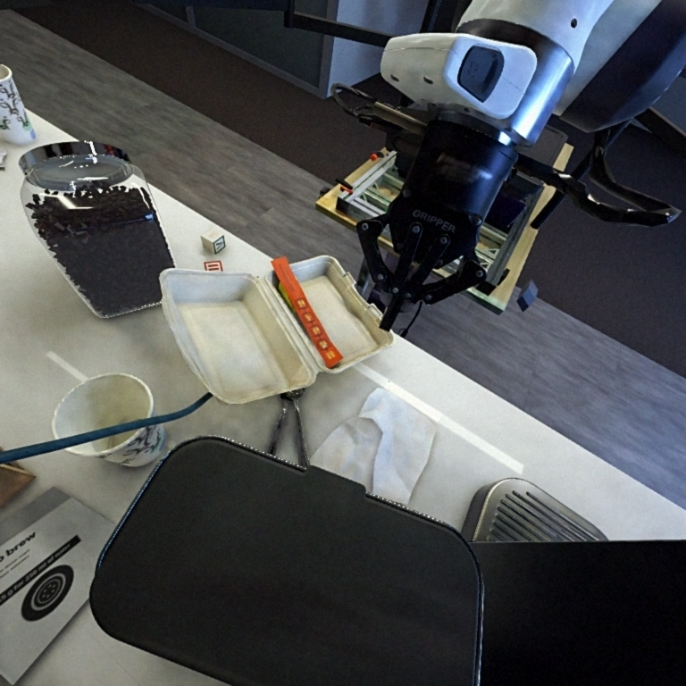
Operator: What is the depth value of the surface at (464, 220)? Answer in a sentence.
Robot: The surface at (464, 220) sits 26.9 centimeters from the camera.
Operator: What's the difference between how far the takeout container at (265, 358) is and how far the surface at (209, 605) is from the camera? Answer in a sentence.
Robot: Seen from the camera, the takeout container at (265, 358) lies further off than the surface at (209, 605) by about 30.2 centimeters.
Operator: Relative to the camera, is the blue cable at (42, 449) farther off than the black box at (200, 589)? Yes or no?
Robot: Yes
